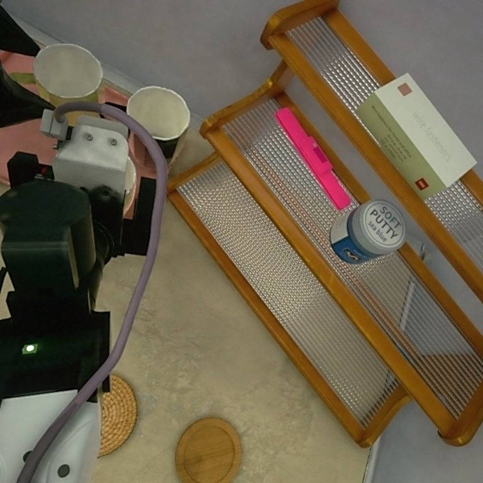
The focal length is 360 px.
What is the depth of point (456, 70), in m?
0.414
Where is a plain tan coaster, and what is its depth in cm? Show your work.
Pixel: (212, 460)
Opposite edges: (176, 449), (241, 449)
Size in the image = 241 − 176 = 65 px
Real size ≈ 9.0 cm
Depth = focal length × real size ÷ size in the image = 360 × 9.0 ÷ 65 = 49.8 cm
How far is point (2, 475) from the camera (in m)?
0.178
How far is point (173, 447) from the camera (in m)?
0.483
